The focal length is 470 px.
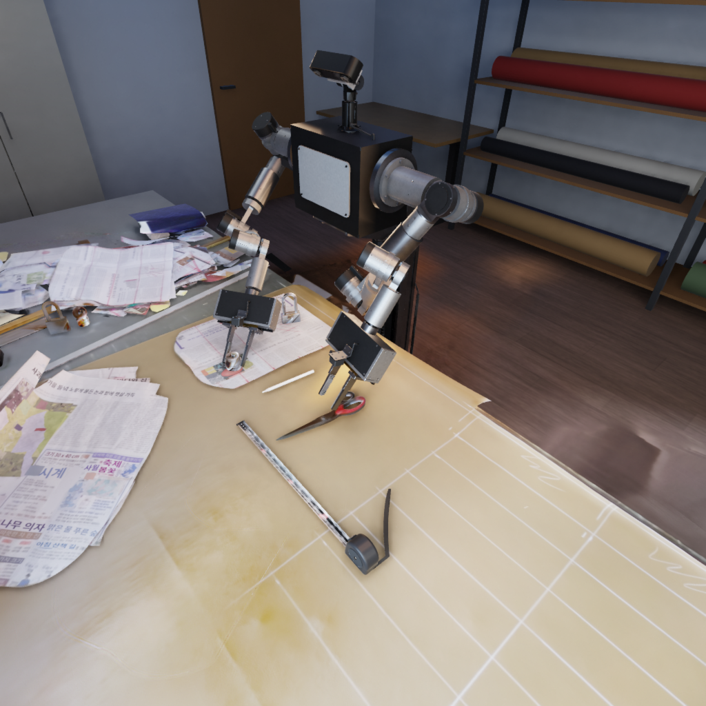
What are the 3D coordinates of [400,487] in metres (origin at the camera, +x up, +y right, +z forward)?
(-0.268, 0.095, 0.942)

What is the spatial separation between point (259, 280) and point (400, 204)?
16.57 inches

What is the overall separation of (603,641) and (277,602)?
0.51m

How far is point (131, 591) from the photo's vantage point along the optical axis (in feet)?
2.54

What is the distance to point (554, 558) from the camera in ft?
2.71

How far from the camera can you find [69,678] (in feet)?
2.22

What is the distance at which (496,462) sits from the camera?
0.99 metres

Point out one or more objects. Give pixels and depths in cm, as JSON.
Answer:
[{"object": "long metal ruler", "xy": [87, 348], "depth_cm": 127.5}, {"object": "newspaper scrap", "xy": [37, 273], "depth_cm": 154.0}, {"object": "black tape measure", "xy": [363, 551], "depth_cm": 77.7}]

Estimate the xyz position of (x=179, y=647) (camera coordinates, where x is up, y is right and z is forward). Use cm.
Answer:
(-44.1, -26.0, 71.1)

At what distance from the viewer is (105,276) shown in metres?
1.52

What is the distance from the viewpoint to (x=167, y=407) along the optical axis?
1099 millimetres

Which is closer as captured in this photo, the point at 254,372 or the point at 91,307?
the point at 254,372

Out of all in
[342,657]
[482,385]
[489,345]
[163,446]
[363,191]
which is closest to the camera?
[342,657]

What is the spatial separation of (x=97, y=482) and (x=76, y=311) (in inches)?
24.20

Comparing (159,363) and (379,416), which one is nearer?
(379,416)

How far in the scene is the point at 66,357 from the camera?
4.080 feet

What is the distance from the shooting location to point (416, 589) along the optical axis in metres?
0.79

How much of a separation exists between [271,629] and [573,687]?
446 mm
